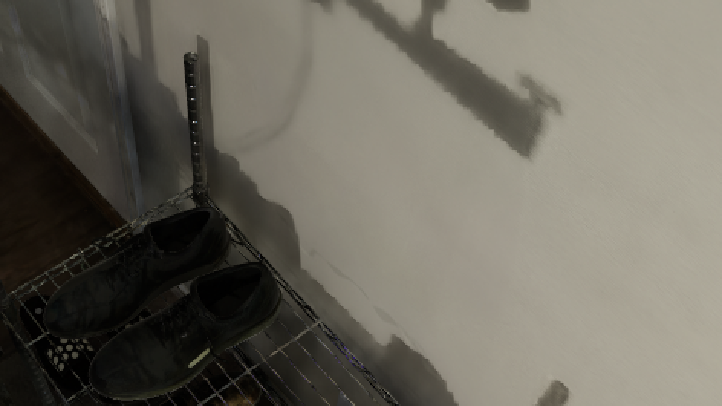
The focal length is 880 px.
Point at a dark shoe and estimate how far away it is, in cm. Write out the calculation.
Location: (118, 369)
Edge pixels: (106, 396), (275, 276)
Span in pixels = √((275 − 106)² + (396 − 276)²) = 207 px
Actual span ≈ 30.1 cm
Depth = focal length × actual span / span in pixels = 880 × 30.1 / 207 = 128.0 cm
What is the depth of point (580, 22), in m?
0.738
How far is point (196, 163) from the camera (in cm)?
144.0
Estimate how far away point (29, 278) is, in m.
2.075
